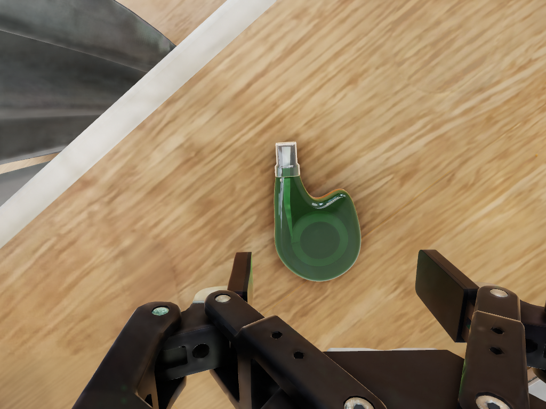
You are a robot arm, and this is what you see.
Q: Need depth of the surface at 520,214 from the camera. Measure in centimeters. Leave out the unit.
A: 22.3
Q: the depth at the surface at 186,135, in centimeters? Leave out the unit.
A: 20.6
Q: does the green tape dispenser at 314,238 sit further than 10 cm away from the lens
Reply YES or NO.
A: YES.
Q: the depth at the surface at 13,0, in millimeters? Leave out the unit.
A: 281
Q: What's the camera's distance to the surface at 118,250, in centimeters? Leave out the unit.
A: 22.4
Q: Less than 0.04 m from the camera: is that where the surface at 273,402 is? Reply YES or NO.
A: NO.
